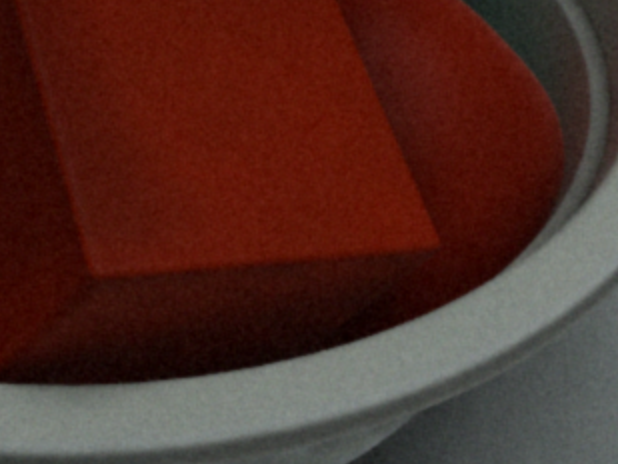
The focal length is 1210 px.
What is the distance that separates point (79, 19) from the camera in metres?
0.116

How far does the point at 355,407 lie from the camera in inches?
4.33

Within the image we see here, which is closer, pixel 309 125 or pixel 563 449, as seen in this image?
pixel 309 125

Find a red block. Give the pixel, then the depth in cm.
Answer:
(255,165), 11.5 cm

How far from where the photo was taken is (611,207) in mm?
132

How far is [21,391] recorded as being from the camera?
109 millimetres

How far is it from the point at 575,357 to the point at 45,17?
11.5 centimetres

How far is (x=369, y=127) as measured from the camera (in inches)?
4.90

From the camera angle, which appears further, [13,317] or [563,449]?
[563,449]

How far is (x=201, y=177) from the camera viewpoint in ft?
0.366

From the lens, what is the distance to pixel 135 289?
105 mm

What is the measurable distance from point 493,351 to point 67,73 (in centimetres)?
4.8

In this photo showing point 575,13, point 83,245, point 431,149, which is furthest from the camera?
point 575,13

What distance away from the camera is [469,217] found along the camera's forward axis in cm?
14.1

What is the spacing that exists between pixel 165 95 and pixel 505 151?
0.153 feet

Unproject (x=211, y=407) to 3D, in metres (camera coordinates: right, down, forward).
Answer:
(-0.009, 0.016, 0.109)

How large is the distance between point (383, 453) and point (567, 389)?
33mm

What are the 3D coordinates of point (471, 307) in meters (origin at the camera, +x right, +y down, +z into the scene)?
(0.016, 0.007, 0.120)
